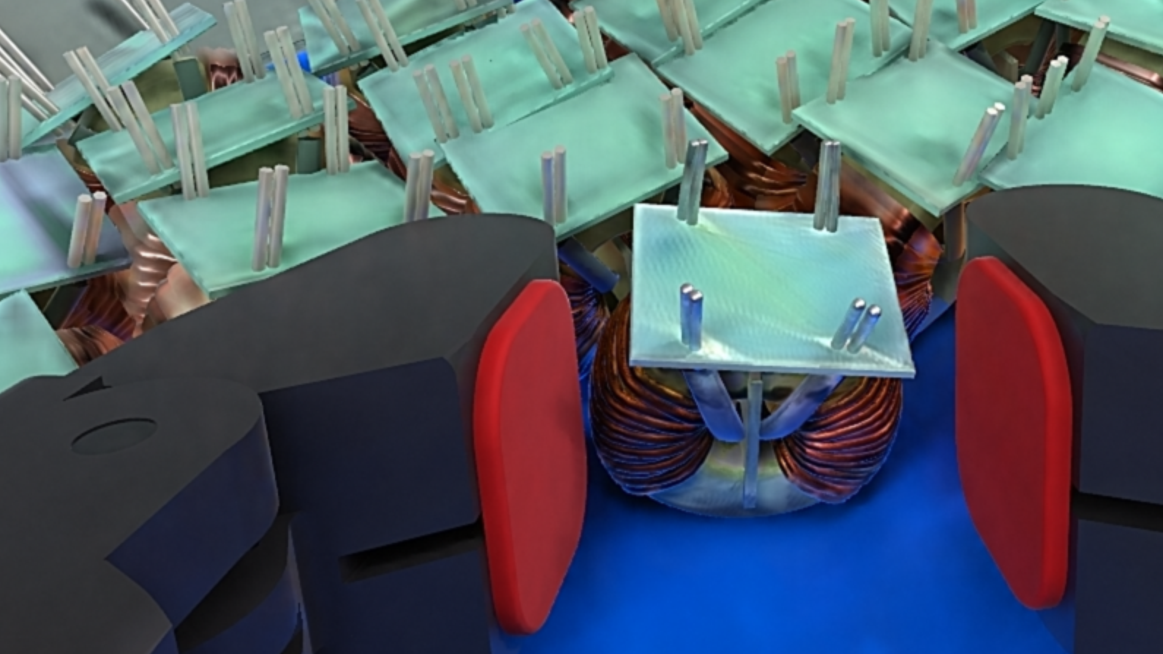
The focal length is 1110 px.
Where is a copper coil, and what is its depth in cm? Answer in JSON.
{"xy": [796, 340], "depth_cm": 13.7}
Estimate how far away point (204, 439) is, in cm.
8.4
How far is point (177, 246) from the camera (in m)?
0.14
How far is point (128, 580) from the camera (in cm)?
6.7
